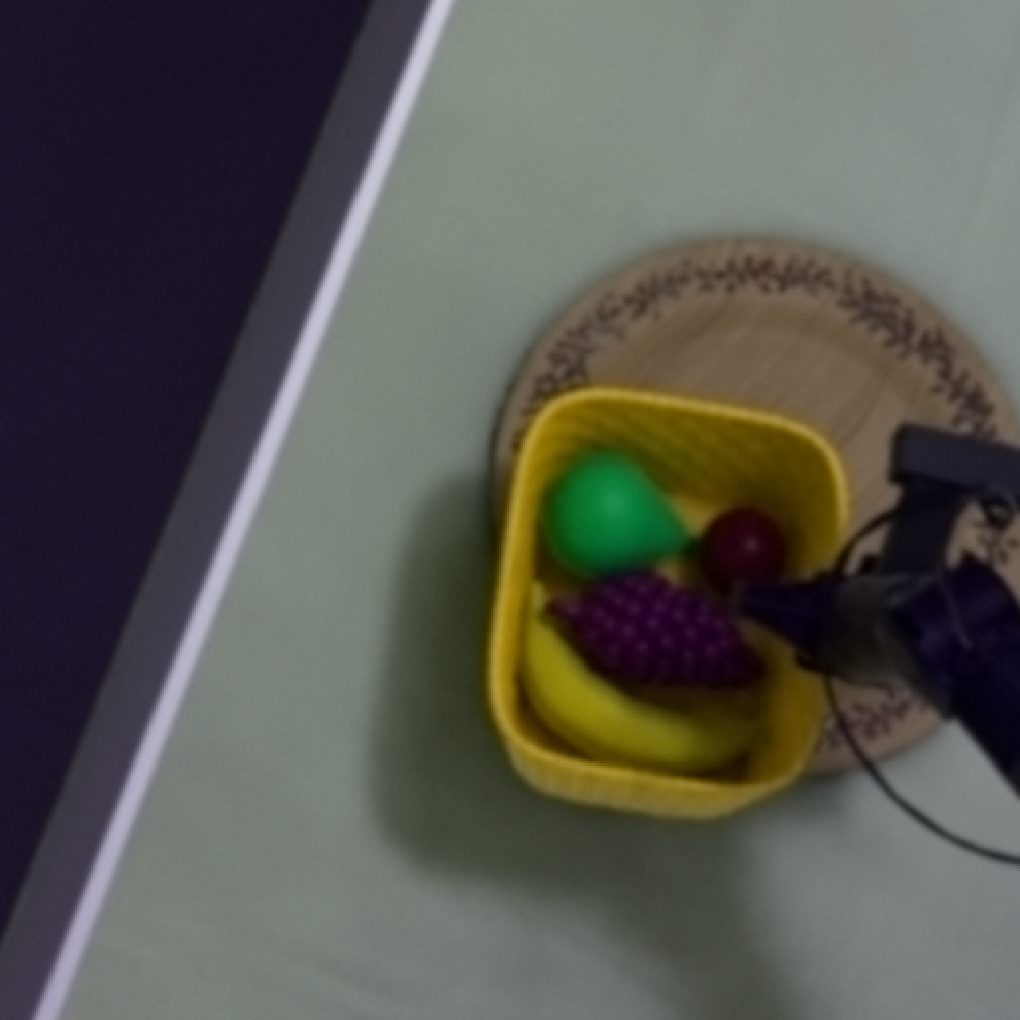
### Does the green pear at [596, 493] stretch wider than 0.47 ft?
no

